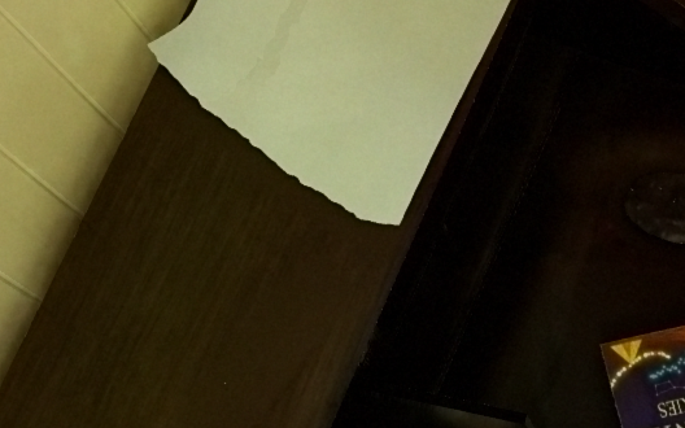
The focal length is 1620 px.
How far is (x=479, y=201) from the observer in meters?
1.575

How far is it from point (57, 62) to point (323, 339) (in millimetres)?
310

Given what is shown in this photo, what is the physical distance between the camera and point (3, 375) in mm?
1405

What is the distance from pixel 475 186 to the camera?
1581 mm

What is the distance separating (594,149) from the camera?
1.572m

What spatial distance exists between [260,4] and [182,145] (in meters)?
0.143

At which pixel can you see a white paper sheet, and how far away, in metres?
(302, 23), 1.390 metres

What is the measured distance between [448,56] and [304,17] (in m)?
0.133

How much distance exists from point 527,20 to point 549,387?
336mm

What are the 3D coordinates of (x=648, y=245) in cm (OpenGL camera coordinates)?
(28.3, -2.8, -153.4)

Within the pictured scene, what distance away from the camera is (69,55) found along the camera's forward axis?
1.316 metres

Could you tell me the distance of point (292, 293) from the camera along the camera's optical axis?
52.00 inches

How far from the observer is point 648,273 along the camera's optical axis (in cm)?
152.6

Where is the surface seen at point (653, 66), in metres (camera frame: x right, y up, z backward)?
(0.296, 0.141, -1.565)

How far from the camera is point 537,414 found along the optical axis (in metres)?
1.508
